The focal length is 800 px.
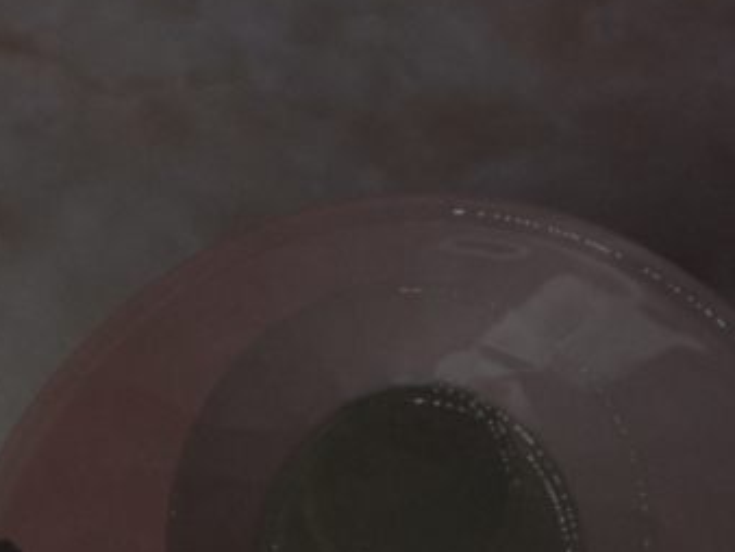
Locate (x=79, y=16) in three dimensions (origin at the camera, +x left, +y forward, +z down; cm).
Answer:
(9.5, 26.2, -8.6)

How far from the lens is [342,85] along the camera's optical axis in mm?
253

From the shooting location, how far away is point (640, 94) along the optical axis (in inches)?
9.74

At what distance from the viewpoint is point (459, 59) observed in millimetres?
252

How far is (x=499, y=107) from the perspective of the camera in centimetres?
24.9

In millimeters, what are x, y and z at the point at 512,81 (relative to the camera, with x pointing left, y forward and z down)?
(-47, 250, -63)

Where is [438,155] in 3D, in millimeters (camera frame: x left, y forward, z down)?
(-22, 247, -38)

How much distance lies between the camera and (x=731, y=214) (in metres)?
0.24

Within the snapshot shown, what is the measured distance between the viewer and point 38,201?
0.25 metres

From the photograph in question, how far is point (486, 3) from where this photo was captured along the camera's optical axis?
25.5 cm

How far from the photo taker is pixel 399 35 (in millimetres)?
255

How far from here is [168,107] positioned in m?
0.25
